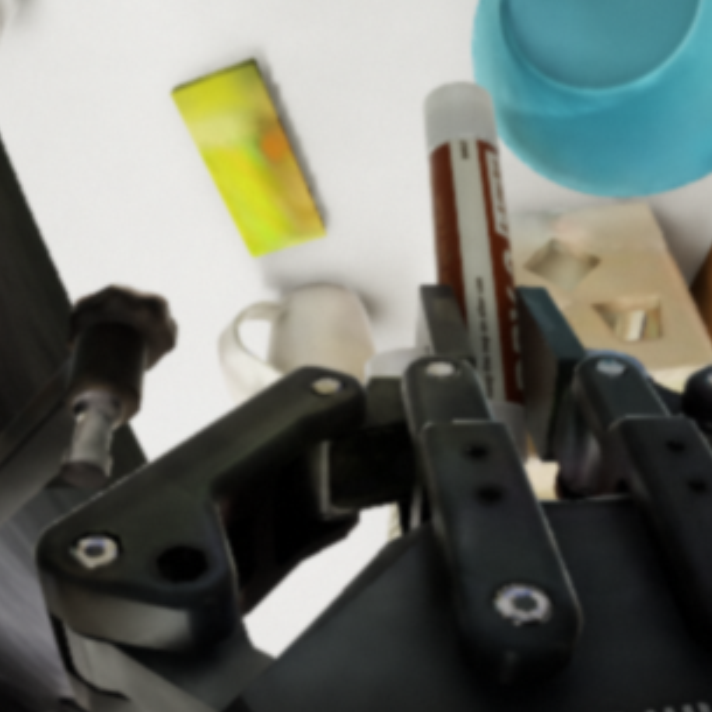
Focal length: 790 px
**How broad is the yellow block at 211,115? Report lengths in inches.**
2.0 in

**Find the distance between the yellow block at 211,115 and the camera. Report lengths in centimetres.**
43.5 cm

